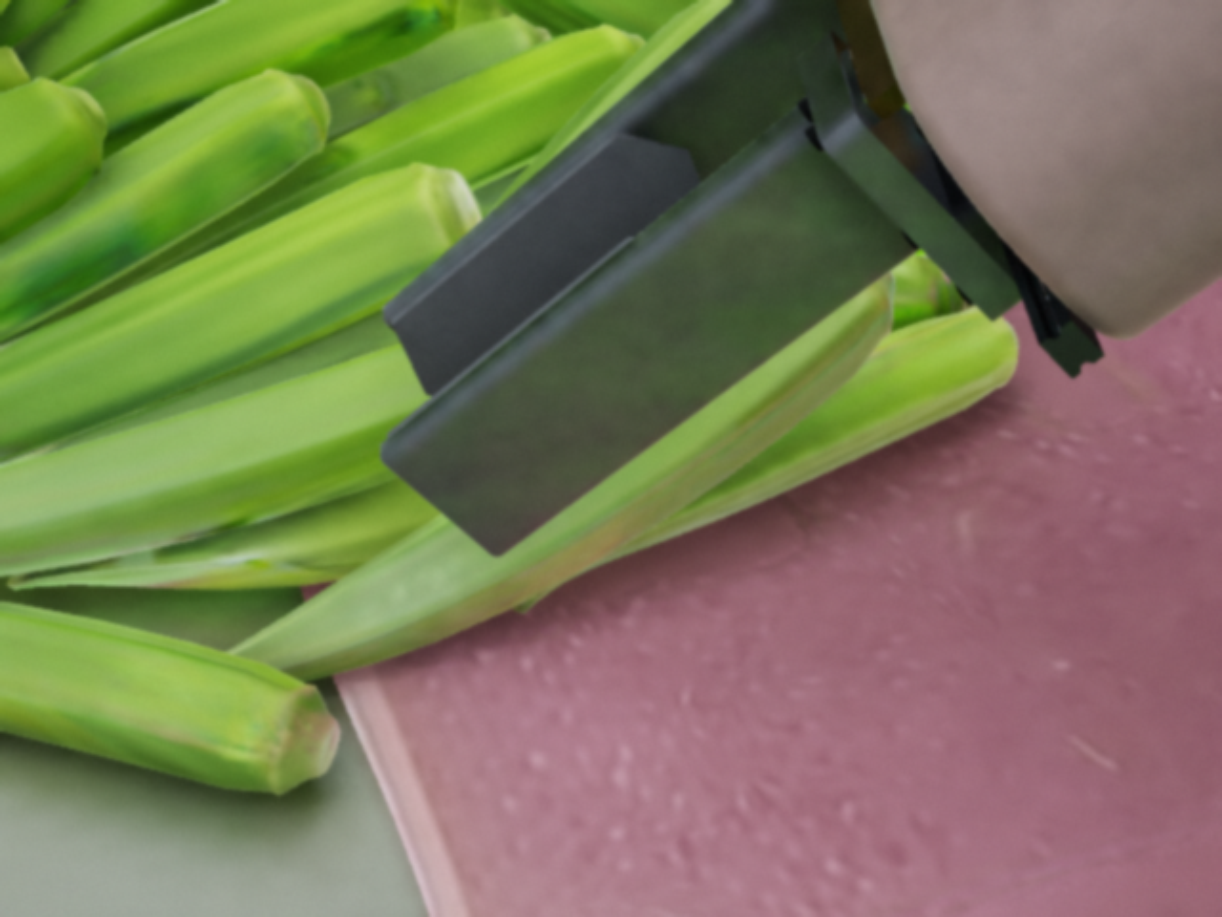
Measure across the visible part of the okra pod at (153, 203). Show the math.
Physical span ~ 2.2 cm
Endpoints: (120, 149), (177, 242)
Span in pixels = sqrt((177 - 120)**2 + (242 - 149)**2) = 109 px
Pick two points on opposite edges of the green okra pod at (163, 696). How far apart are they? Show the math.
Physical span ~ 2.3 cm
Endpoints: (145, 767), (178, 640)
Span in pixels = sqrt((178 - 145)**2 + (767 - 640)**2) = 131 px
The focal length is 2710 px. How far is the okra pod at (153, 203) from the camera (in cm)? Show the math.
Distance = focal length * physical span / span in pixels = 2710 * 2.2 / 109 = 54.7 cm
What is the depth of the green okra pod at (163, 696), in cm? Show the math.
Distance = focal length * physical span / span in pixels = 2710 * 2.3 / 131 = 47.6 cm
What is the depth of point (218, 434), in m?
0.490
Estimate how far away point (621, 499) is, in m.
0.501
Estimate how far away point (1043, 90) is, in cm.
32.0
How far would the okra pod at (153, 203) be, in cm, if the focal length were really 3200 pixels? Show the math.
Distance = focal length * physical span / span in pixels = 3200 * 2.2 / 109 = 64.6 cm
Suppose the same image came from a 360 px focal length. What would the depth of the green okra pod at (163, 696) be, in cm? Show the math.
Distance = focal length * physical span / span in pixels = 360 * 2.3 / 131 = 6.3 cm
